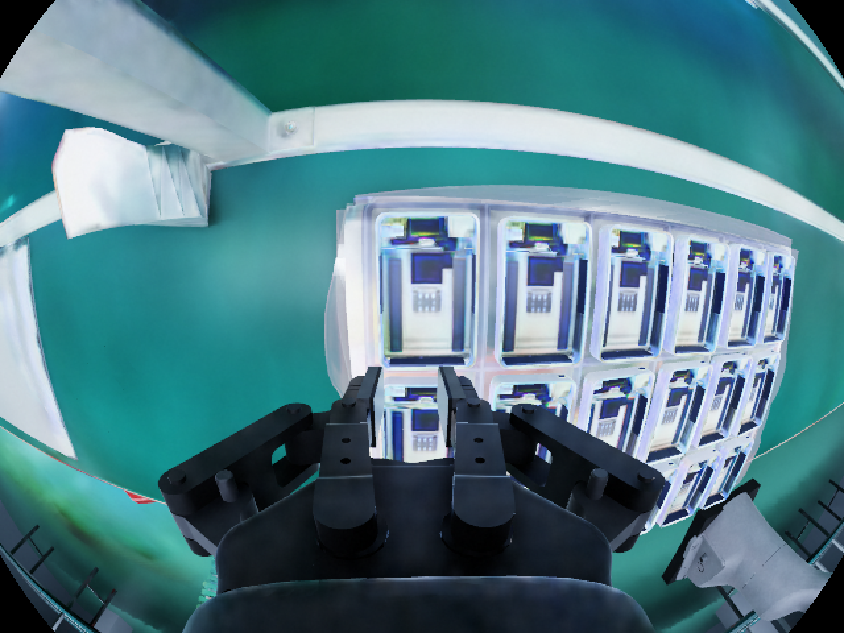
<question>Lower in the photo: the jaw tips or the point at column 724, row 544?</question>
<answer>The point at column 724, row 544</answer>
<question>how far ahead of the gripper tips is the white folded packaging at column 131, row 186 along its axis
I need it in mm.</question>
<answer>47mm</answer>
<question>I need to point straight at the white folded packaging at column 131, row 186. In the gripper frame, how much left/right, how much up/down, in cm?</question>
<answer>Left: 20.3cm / up: 12.2cm</answer>
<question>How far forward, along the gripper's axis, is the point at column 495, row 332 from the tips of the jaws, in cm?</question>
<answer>9.6cm</answer>
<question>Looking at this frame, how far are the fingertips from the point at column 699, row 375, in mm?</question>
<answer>298mm</answer>
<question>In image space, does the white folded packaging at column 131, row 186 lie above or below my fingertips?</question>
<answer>Above</answer>
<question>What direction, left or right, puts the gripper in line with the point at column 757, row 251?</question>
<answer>Right</answer>
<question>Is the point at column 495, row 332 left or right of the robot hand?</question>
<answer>Right</answer>
